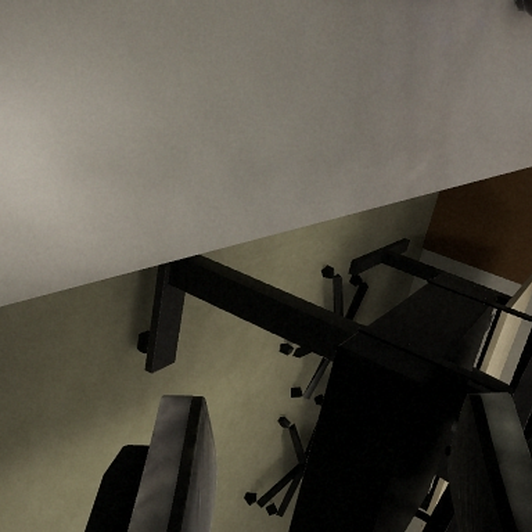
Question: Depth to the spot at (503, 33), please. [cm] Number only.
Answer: 13.6

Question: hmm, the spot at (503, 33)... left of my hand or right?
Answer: right

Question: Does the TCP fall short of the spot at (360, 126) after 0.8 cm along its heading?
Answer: Yep.

